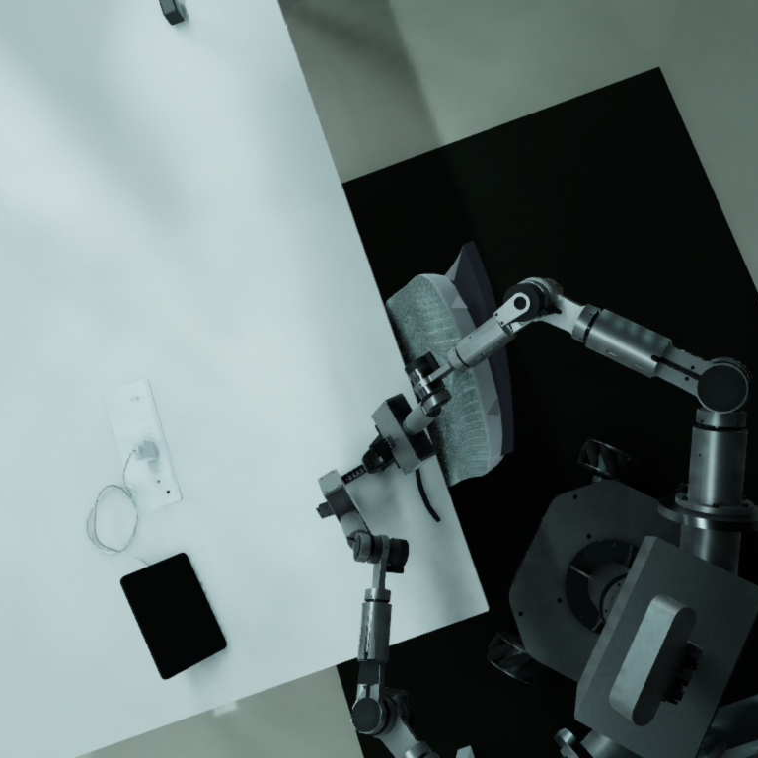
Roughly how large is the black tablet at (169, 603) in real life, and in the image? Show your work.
True span ≈ 22.9 cm
Edges: (152, 564), (195, 664)
Span in pixels = sqrt((195 - 152)^2 + (664 - 564)^2) = 109 px
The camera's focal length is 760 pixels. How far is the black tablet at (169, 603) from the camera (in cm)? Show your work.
Depth = focal length * true span / span in pixels = 760 * 22.9 / 109 = 159.7 cm
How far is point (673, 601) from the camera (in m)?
0.947
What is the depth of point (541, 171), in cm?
254.6
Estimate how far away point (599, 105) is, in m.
2.564
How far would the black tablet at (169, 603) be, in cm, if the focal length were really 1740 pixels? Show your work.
Depth = focal length * true span / span in pixels = 1740 * 22.9 / 109 = 365.6 cm
